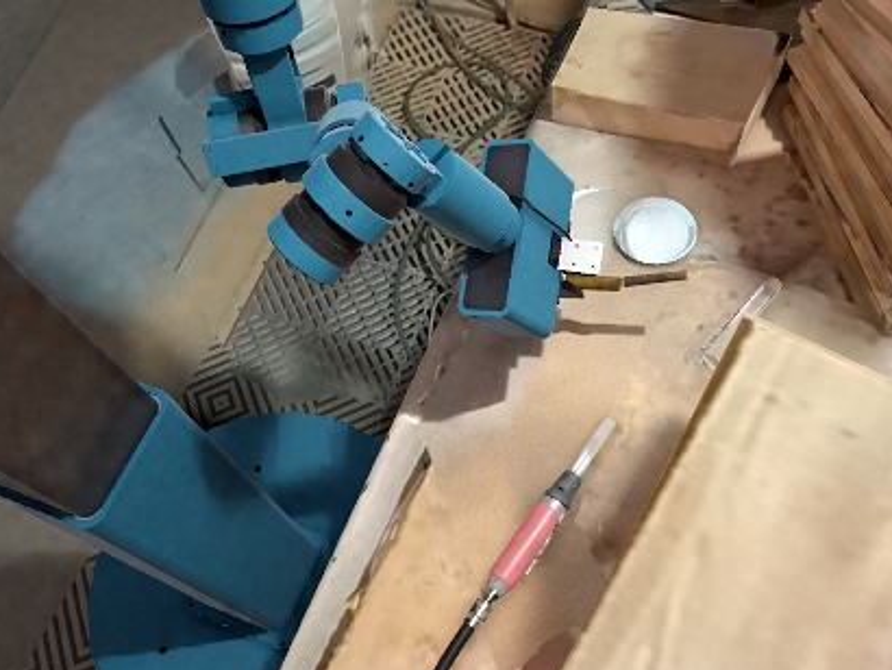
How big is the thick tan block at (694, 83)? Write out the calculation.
Real span ≈ 22.6 cm
Endpoints: (566, 54), (765, 100)
Span in pixels = sqrt((765 - 566)^2 + (100 - 54)^2) = 204 px
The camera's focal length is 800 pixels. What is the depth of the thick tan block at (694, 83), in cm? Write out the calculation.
Depth = focal length * real span / span in pixels = 800 * 22.6 / 204 = 88.6 cm
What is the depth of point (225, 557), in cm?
95.1
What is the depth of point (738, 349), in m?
0.594
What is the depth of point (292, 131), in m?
0.717
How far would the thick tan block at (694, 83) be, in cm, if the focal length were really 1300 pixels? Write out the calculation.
Depth = focal length * real span / span in pixels = 1300 * 22.6 / 204 = 144.0 cm
